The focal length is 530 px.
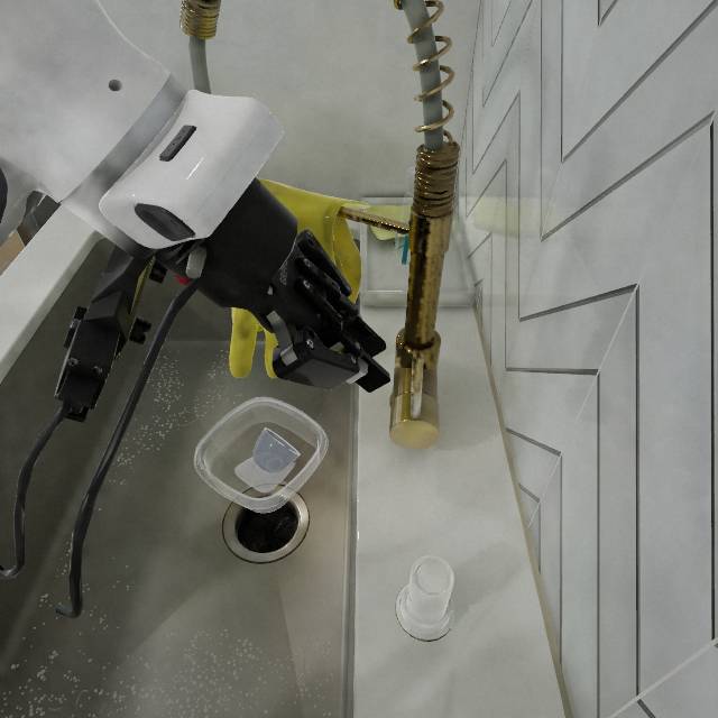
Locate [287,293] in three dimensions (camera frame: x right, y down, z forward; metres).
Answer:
(-0.043, -0.040, 0.319)

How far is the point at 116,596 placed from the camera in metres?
0.643

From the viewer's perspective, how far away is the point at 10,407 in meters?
0.614

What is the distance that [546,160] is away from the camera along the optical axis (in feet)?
1.350

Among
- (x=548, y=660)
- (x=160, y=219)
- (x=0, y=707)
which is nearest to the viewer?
(x=160, y=219)

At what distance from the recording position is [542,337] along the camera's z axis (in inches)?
16.49

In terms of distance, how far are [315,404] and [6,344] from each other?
430 mm

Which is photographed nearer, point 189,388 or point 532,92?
point 532,92

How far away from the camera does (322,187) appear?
32.56 inches

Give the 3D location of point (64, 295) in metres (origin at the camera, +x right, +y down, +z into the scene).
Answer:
(-0.404, -0.087, 0.725)

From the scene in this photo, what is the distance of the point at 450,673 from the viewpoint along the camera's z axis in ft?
1.222

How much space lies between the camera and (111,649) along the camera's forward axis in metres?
0.602

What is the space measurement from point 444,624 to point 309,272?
0.893 ft

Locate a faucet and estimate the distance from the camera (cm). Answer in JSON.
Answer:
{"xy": [426, 199], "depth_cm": 37.8}

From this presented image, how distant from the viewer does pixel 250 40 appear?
0.687m

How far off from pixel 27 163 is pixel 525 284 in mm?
372

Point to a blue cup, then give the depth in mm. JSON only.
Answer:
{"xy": [274, 458], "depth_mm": 739}

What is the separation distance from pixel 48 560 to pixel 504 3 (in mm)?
833

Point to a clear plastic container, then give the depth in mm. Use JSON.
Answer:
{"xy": [259, 410], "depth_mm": 819}

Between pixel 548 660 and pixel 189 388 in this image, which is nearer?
pixel 548 660
